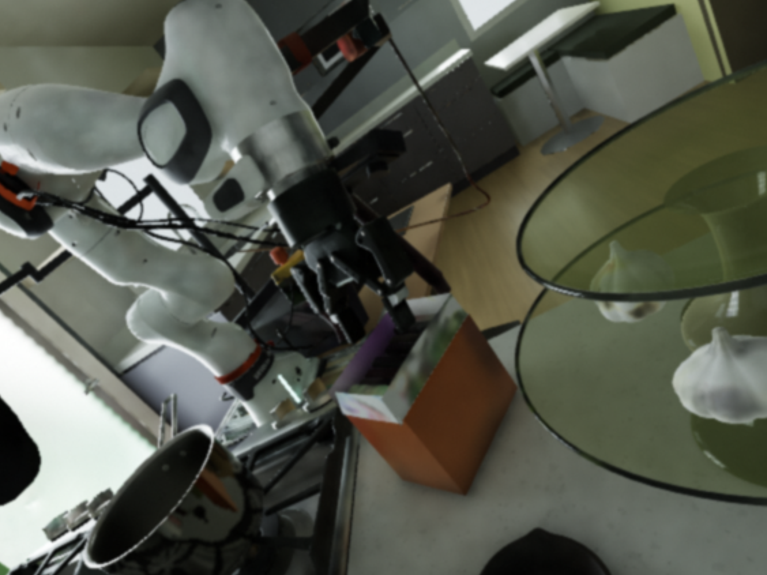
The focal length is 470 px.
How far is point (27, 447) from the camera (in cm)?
24.4
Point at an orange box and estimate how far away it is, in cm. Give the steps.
Position in the image: (451, 427)
Edges: (374, 449), (490, 347)
Apparent span = √((490 − 374)² + (449 − 347)²) = 154 px
Physical span ≈ 15.6 cm
Depth = focal length × physical span ÷ apparent span = 470 × 15.6 ÷ 154 = 47.6 cm
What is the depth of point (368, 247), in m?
0.412
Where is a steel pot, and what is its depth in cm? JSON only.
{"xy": [161, 556], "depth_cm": 43.8}
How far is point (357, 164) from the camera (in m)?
0.474
